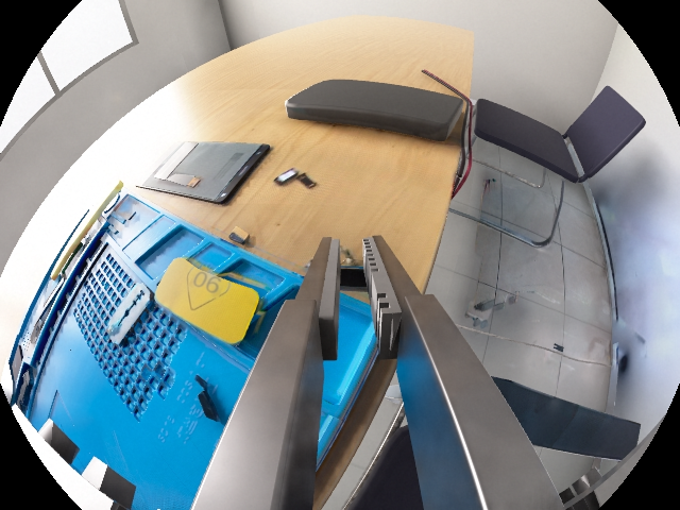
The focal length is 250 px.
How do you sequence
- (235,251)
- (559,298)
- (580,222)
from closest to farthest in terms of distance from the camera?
(235,251)
(559,298)
(580,222)

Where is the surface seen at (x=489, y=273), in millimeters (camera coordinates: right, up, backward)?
(621, -77, -913)

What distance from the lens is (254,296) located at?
0.359ft

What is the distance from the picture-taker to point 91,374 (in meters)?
0.09

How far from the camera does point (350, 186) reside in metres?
0.15

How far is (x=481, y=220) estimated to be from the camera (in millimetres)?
1031

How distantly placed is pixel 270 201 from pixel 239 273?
2.09 inches

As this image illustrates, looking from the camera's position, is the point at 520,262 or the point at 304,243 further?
the point at 520,262

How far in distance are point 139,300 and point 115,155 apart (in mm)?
300

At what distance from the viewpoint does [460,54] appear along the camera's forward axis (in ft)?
1.24

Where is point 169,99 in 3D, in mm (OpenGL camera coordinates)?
(-322, 294, -330)

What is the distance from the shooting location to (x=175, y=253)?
0.443 feet

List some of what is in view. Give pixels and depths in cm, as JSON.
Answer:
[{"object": "dark grey rounded slab", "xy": [427, 120], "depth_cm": 17.0}, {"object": "razor blade", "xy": [118, 334], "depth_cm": 10.2}, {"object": "cream tool handle", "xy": [95, 215], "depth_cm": 14.5}, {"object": "yellow card", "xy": [216, 300], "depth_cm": 10.9}]

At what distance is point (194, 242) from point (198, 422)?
103mm

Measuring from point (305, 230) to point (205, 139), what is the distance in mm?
171

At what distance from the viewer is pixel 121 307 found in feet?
0.36

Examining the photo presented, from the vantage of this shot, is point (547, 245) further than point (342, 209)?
Yes

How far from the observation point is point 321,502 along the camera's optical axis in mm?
67
